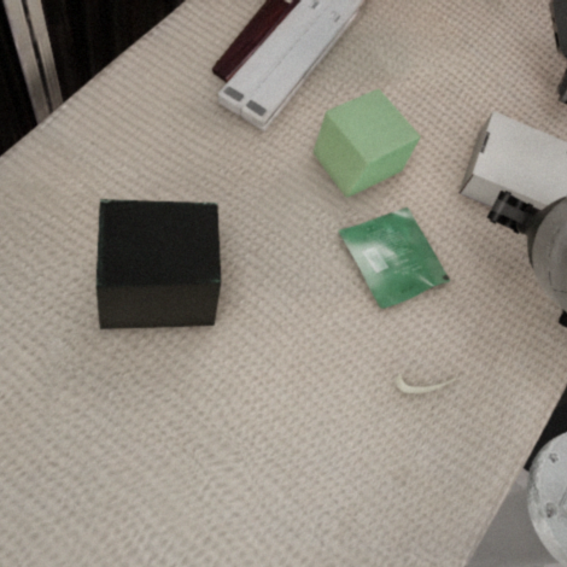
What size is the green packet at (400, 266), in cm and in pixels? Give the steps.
Real span ≈ 9.5 cm
Endpoints: (374, 218), (416, 296)
Span in the image = √((416 - 374)² + (296 - 218)²) = 89 px
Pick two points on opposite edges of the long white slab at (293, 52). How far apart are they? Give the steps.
Real span ≈ 6.5 cm
Endpoints: (270, 34), (314, 69)
Span in the image = √((314 - 270)² + (69 - 34)²) = 56 px
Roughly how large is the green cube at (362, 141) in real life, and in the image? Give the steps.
Real span ≈ 9.9 cm
Endpoints: (325, 170), (401, 113)
Span in the image = √((401 - 325)² + (170 - 113)²) = 95 px
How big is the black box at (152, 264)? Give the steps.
Real span ≈ 10.1 cm
Endpoints: (96, 264), (220, 264)
Span in the image = 220 - 96 = 124 px
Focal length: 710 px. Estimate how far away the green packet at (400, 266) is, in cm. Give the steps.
Depth = focal length · real span / span in the image = 710 · 9.5 / 89 = 75.8 cm
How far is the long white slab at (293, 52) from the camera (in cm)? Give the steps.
Depth = focal length · real span / span in the image = 710 · 6.5 / 56 = 82.4 cm
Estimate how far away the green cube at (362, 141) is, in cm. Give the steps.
Depth = focal length · real span / span in the image = 710 · 9.9 / 95 = 74.0 cm
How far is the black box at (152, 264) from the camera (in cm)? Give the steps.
Depth = focal length · real span / span in the image = 710 · 10.1 / 124 = 57.8 cm
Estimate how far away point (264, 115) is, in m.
0.771
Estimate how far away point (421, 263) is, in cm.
73.8
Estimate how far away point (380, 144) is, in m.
0.717
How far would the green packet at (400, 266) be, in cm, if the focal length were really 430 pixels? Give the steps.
Depth = focal length · real span / span in the image = 430 · 9.5 / 89 = 45.9 cm
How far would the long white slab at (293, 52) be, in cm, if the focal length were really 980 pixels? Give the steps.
Depth = focal length · real span / span in the image = 980 · 6.5 / 56 = 113.8 cm
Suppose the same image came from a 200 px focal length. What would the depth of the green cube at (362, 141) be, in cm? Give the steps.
Depth = focal length · real span / span in the image = 200 · 9.9 / 95 = 20.8 cm
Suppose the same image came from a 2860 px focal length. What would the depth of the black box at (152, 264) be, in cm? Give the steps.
Depth = focal length · real span / span in the image = 2860 · 10.1 / 124 = 233.0 cm
